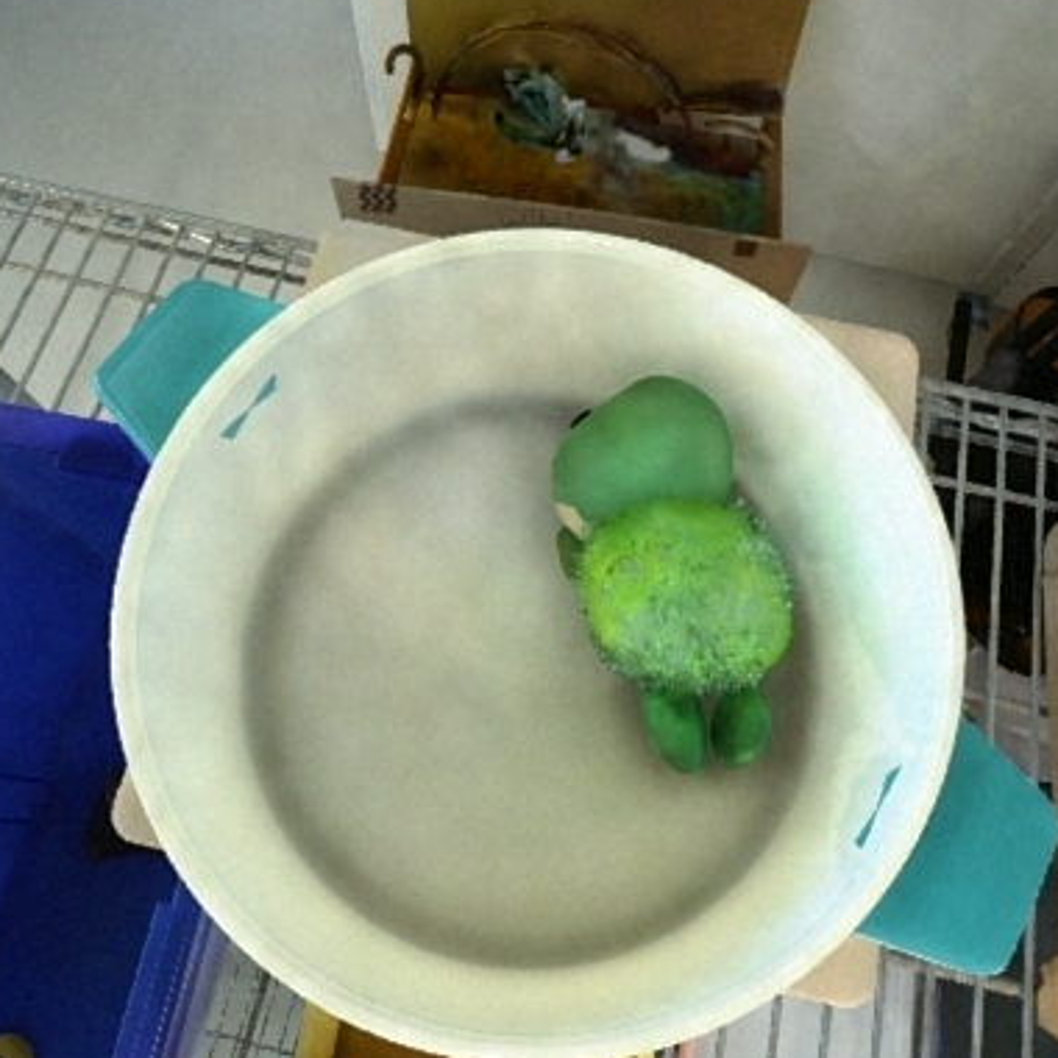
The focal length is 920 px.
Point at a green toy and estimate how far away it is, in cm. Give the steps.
Position in the image: (714, 619)
Opposite edges: (602, 404), (757, 756)
Apparent size = √((757 − 602)² + (756 − 404)²) = 385 px
True size ≈ 7.5 cm
Depth = focal length × true size ÷ apparent size = 920 × 7.5 ÷ 385 = 17.9 cm
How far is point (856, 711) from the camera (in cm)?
16.5
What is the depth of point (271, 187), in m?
1.37
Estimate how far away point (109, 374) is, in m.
0.15
